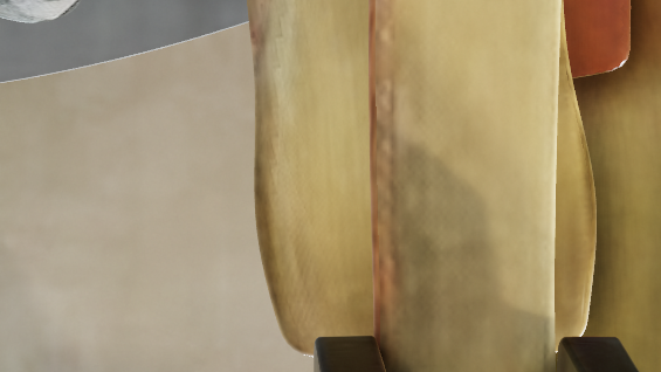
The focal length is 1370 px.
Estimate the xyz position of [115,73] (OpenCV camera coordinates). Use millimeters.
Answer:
(-156, -82, 988)

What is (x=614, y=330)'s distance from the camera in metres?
0.240

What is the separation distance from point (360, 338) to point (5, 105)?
2.826 feet

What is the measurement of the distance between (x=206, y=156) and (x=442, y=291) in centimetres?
79.3

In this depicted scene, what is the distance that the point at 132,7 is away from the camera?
60.3 cm

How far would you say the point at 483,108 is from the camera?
162mm

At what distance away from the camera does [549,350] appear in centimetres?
16.3

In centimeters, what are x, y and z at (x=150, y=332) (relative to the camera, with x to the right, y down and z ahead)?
(-11.8, 9.6, 89.3)

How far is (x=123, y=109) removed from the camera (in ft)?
3.192

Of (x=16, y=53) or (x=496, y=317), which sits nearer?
(x=496, y=317)

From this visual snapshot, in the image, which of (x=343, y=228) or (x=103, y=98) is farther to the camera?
(x=103, y=98)

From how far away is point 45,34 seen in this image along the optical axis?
61.9 cm

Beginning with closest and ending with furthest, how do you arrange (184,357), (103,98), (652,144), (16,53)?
(652,144), (16,53), (184,357), (103,98)

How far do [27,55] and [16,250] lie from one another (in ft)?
1.063

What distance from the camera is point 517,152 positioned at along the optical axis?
0.533 feet

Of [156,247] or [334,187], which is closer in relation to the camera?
[334,187]

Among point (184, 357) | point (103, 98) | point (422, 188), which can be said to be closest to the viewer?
point (422, 188)

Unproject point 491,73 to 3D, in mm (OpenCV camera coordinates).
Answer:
(19, -13, 162)

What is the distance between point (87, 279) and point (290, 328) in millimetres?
686

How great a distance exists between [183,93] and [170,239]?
0.114m

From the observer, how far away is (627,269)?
0.240 m

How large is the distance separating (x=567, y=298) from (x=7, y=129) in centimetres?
79.9

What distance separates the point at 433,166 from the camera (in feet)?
0.530
